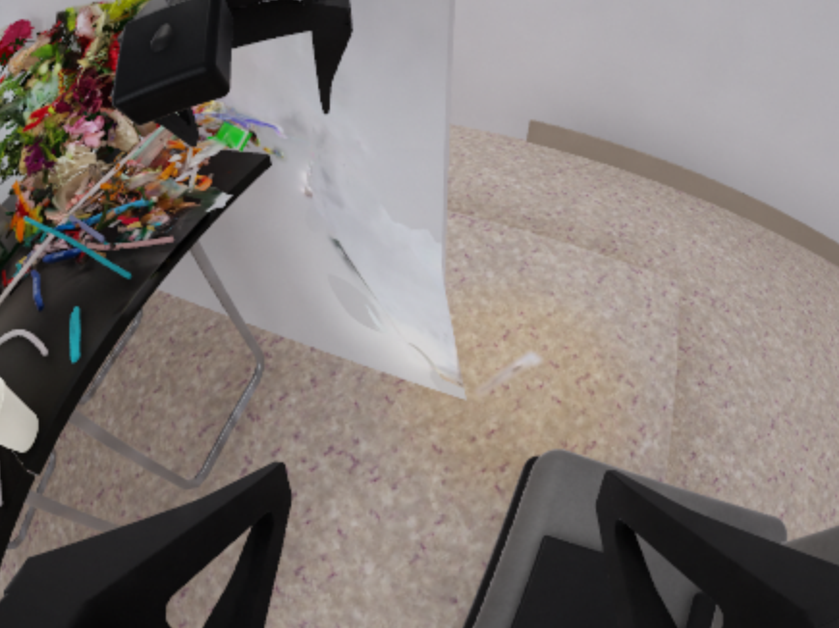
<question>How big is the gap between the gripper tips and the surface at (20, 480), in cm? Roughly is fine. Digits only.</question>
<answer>40</answer>
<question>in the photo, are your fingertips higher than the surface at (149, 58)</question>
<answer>no</answer>
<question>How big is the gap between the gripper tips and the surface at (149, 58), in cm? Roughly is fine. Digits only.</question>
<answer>17</answer>
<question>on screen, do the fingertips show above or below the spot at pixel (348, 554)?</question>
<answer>above</answer>
